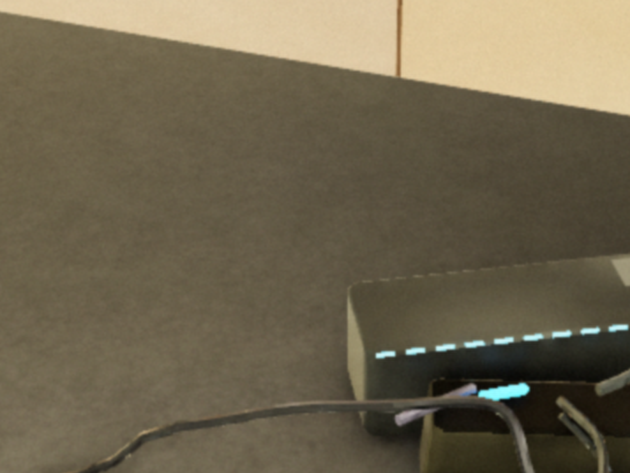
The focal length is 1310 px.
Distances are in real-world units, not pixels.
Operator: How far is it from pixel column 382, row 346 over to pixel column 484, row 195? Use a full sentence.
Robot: The distance of pixel column 382, row 346 from pixel column 484, row 195 is about 26.5 centimetres.
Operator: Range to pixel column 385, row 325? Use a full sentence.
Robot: Pixel column 385, row 325 sits 71.0 centimetres from the camera.
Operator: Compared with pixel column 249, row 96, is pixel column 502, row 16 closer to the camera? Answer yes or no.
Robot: No
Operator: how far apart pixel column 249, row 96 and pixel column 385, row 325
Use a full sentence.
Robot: The actual distance between pixel column 249, row 96 and pixel column 385, row 325 is close to 38.6 centimetres.
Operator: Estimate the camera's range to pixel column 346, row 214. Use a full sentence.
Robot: The distance from the camera to pixel column 346, row 214 is 91.3 centimetres.
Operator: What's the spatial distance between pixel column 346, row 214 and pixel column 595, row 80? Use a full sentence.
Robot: distance from pixel column 346, row 214 to pixel column 595, row 80 is roughly 153.6 centimetres
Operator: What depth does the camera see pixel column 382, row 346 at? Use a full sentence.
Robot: The estimated depth of pixel column 382, row 346 from the camera is 69.5 centimetres.
